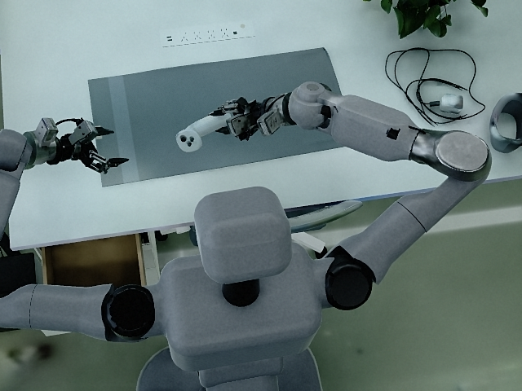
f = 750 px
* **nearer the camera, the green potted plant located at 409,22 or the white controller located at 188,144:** The white controller
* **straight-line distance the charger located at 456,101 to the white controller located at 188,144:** 0.83 m
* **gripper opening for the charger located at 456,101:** 0.07 m
